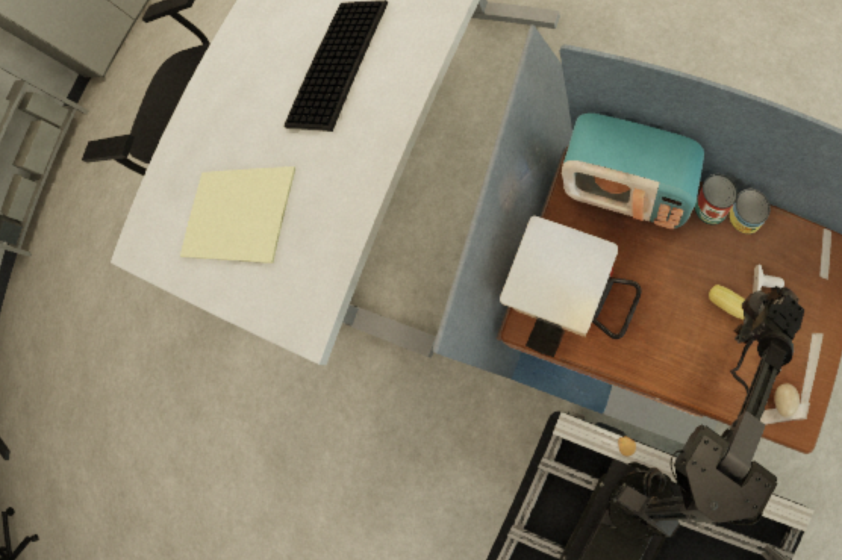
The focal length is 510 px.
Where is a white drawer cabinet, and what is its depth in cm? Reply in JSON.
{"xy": [548, 289], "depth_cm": 76.4}
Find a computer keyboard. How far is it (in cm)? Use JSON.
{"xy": [364, 21], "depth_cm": 99.5}
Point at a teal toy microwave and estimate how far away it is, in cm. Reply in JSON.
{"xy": [641, 173], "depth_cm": 69.1}
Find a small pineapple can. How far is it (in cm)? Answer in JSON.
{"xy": [745, 221], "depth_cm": 72.0}
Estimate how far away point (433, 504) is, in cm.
154.1
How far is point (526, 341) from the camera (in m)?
0.865
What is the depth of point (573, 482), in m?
0.793
